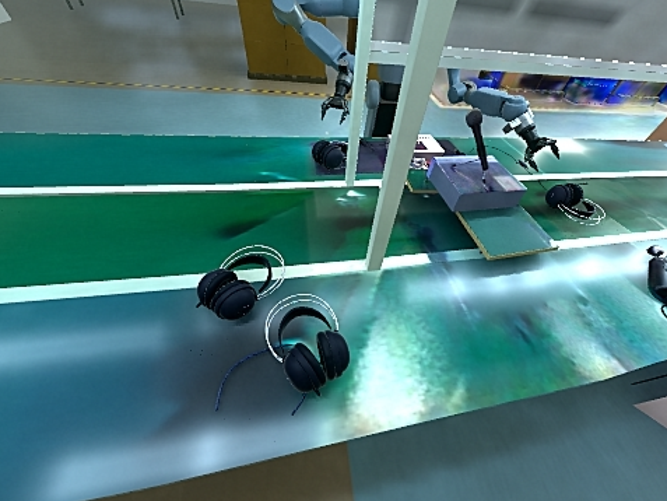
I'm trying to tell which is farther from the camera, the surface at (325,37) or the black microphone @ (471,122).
the surface at (325,37)
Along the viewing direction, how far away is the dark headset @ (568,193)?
about 39.5in
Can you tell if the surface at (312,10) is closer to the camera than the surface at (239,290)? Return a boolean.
false
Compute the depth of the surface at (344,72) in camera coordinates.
about 45.1in
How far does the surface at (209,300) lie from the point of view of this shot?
about 25.4in
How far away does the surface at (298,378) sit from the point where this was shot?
about 20.6in
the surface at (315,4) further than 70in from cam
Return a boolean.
false
